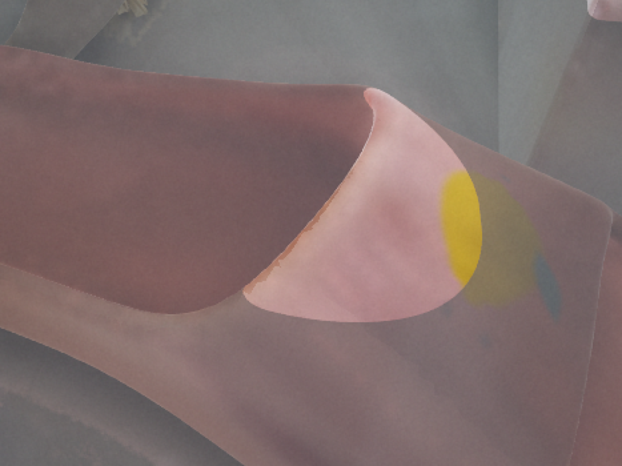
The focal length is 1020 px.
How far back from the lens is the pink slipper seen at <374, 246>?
It's 8.2 inches away.
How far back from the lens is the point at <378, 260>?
It's 8.2 inches away.
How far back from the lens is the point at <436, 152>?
It's 8.9 inches away.
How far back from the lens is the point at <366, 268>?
It's 8.2 inches away.
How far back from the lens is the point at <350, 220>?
It's 8.1 inches away.
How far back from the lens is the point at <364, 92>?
It's 9.5 inches away.
